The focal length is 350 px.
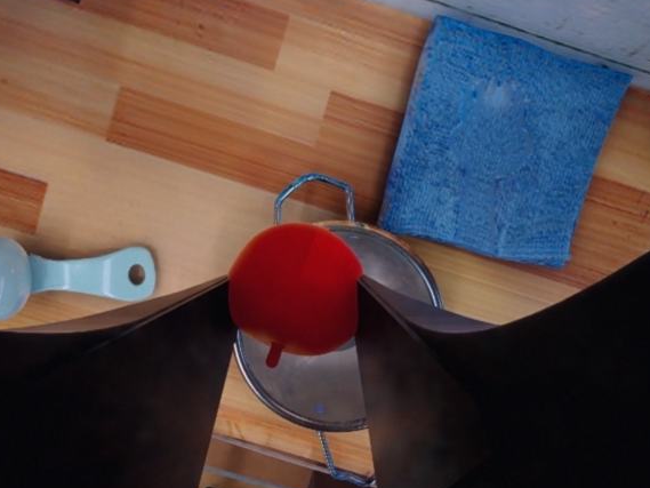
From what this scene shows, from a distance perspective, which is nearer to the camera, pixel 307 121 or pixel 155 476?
pixel 155 476

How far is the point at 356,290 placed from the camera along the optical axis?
10.5cm

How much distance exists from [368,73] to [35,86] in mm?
170

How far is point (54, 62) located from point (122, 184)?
69 mm

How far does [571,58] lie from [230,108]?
171 millimetres

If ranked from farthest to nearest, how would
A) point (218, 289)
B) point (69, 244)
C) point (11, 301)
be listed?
point (69, 244) → point (11, 301) → point (218, 289)

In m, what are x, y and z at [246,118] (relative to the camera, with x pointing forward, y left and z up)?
(0.179, 0.041, 0.065)

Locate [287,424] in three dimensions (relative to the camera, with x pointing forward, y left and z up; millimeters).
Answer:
(190, 21, -99)

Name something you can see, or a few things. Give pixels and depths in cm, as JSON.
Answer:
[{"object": "red sphere", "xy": [305, 309], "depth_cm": 9.4}, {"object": "blue folded cloth", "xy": [503, 104], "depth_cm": 17.3}, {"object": "brush", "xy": [2, 295], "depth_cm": 15.6}]

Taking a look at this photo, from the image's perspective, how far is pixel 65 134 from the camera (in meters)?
0.18

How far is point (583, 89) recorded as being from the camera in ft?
0.57

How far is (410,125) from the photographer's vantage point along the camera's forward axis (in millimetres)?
171

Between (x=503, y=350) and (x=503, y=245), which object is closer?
(x=503, y=350)

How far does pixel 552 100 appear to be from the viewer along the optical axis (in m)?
0.17

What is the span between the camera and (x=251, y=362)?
162 millimetres

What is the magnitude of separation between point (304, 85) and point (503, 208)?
0.12 m

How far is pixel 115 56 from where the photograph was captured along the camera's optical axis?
0.17 meters

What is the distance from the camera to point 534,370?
2.6 cm
